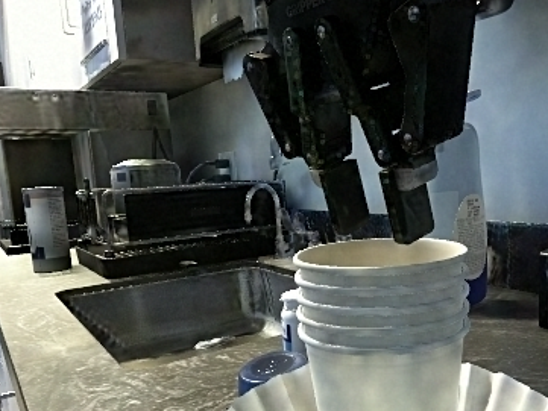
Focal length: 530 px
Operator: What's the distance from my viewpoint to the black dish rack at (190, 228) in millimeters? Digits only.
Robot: 1145
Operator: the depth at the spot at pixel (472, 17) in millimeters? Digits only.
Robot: 194
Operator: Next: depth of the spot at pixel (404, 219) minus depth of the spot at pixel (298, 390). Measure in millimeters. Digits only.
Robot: -94
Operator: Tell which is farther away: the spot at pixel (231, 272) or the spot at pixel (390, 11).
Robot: spot at pixel (231, 272)
